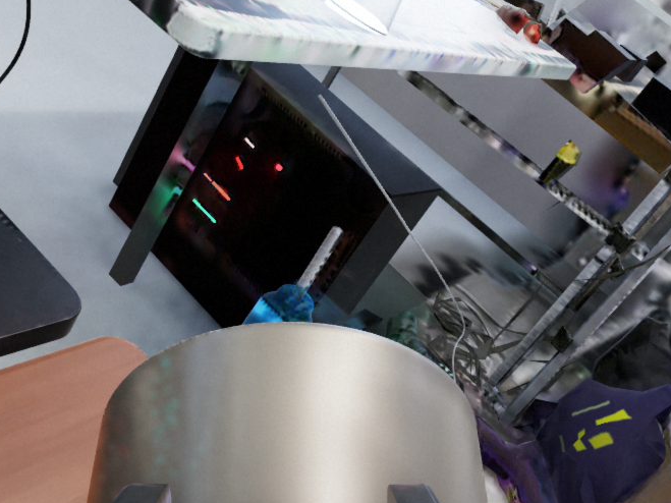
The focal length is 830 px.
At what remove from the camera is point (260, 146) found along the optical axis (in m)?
1.732

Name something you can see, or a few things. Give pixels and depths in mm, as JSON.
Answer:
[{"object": "blue container", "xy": [290, 295], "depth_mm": 1608}]

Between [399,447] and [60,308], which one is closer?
[399,447]

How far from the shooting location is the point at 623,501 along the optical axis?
1.862 m

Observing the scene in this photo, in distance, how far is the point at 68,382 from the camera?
35.8 centimetres

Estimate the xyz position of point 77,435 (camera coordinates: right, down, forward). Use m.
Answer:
(-0.107, 0.076, 0.337)

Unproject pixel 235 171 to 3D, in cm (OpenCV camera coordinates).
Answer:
(-21.3, -16.9, 177.4)

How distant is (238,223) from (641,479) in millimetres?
1045

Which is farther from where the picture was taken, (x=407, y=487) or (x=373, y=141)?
(x=373, y=141)

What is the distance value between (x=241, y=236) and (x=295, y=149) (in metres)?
0.234

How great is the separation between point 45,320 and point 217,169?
141.0cm

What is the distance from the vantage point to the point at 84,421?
34.5 centimetres

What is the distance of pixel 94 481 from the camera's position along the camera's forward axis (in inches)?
6.69

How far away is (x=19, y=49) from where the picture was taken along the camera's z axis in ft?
2.310

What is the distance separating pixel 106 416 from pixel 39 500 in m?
0.147

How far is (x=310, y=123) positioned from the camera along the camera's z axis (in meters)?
1.662

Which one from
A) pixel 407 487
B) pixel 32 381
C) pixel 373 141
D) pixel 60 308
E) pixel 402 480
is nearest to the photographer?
pixel 407 487

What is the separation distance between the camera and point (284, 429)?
5.92 inches
